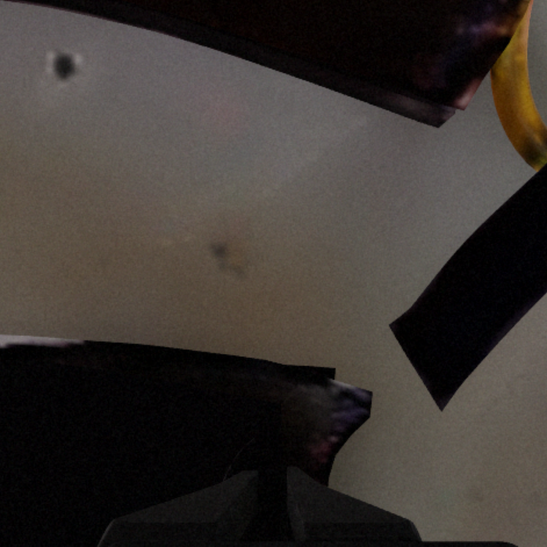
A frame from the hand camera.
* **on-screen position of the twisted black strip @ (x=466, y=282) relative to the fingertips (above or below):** above
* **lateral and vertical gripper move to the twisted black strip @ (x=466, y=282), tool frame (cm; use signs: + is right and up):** 6.3, 5.8
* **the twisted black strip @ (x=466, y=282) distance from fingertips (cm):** 8.9
